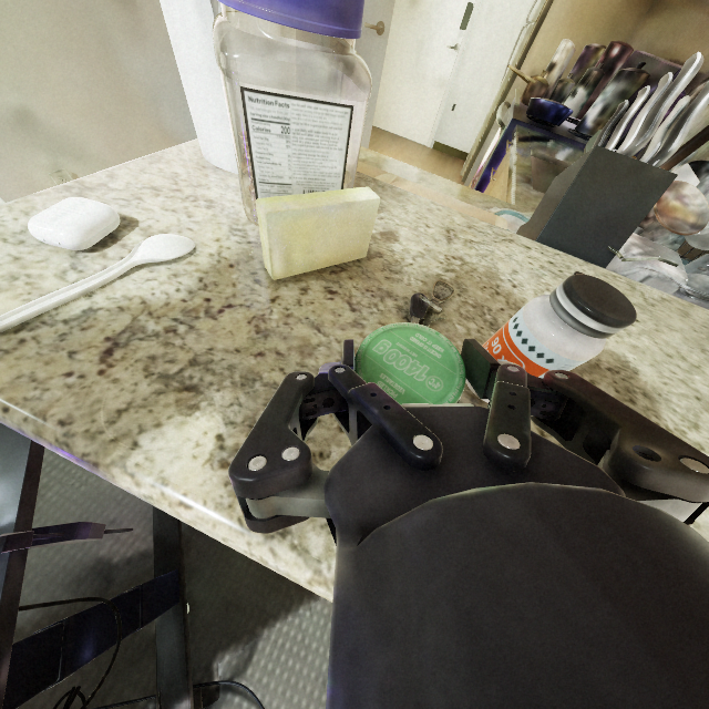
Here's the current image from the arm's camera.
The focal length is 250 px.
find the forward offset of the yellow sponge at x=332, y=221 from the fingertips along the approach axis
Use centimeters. 10 cm.
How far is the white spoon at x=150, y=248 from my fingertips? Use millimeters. 243 mm.
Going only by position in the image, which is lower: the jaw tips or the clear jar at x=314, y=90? The jaw tips.
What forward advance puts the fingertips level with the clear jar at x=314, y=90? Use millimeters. 119 mm.
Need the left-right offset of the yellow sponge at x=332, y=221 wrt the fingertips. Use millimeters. Left: 58 mm.
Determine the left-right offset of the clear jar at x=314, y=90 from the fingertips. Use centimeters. Left: 7 cm.
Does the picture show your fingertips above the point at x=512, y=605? Yes.
